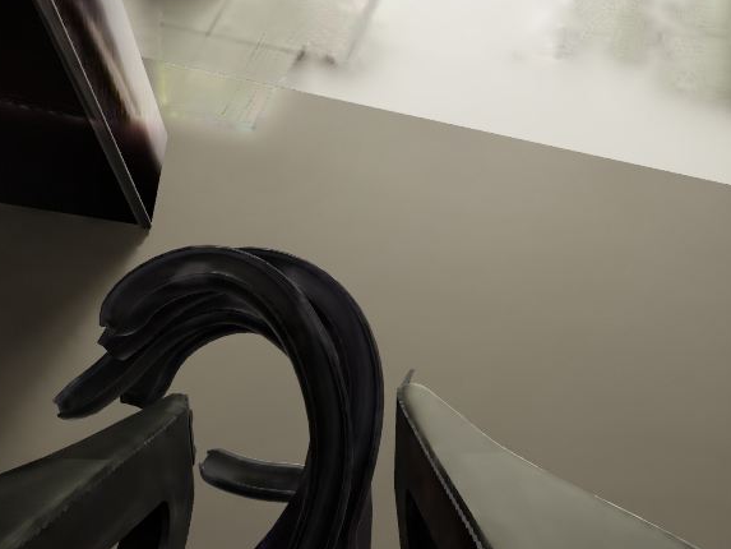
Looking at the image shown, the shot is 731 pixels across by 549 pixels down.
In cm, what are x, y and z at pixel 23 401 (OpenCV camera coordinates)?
(-69.4, 25.7, 138.8)

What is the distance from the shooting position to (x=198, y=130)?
5.720 ft

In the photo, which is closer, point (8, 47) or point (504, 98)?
point (8, 47)

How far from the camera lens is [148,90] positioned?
1.565 m

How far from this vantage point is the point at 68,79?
1.205 metres

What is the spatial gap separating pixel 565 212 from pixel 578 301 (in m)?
0.235

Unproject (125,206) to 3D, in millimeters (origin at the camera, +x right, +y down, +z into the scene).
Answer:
(-533, -152, 1538)

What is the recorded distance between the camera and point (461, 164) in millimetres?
1713

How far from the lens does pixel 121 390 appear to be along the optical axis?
13.8cm

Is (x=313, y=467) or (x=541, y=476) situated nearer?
(x=541, y=476)

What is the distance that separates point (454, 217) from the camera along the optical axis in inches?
64.38

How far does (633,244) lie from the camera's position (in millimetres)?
1612

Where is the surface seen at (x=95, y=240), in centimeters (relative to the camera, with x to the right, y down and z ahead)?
(-61.8, -7.7, 157.9)

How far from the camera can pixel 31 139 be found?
137.9cm

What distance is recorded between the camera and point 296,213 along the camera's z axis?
1.629 metres

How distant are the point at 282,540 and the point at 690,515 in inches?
55.10

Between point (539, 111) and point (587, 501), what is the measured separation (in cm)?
184.4

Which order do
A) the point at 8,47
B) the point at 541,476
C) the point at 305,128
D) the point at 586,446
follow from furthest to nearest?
the point at 305,128 → the point at 586,446 → the point at 8,47 → the point at 541,476

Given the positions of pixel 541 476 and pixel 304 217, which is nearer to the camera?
pixel 541 476

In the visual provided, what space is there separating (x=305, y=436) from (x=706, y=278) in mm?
953

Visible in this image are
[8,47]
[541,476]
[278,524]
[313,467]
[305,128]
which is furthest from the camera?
[305,128]

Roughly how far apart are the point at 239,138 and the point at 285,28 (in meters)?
0.398

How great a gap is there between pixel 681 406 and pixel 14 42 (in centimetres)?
141.2
